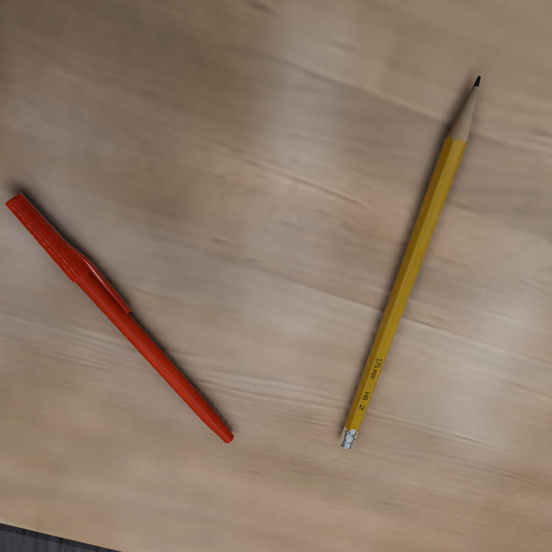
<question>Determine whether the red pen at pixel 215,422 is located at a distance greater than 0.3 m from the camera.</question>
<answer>no</answer>
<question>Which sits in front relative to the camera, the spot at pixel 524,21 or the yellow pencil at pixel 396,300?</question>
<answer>the spot at pixel 524,21</answer>
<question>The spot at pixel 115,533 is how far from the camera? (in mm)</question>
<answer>292 mm</answer>
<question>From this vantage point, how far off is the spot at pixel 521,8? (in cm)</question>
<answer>15.1 cm</answer>
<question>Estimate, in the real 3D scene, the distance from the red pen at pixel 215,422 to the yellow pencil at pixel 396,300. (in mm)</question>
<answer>111 mm</answer>
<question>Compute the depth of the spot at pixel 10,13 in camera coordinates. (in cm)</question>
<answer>16.1 cm</answer>
